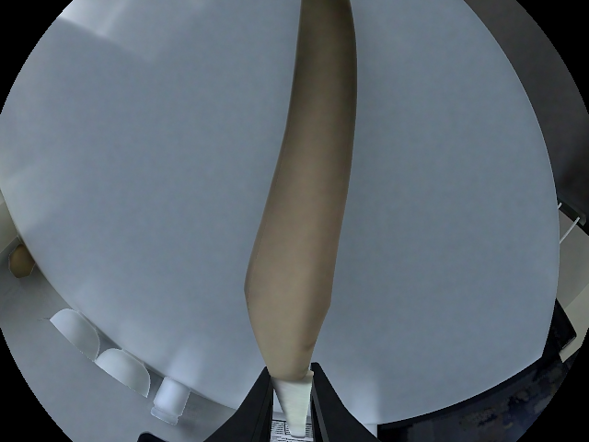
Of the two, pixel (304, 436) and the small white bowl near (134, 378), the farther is the small white bowl near (134, 378).
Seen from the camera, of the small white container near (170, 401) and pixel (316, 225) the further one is the small white container near (170, 401).
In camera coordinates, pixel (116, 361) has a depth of 216 mm.
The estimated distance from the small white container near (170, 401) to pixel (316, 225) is 439 mm.
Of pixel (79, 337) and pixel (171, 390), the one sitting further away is pixel (171, 390).
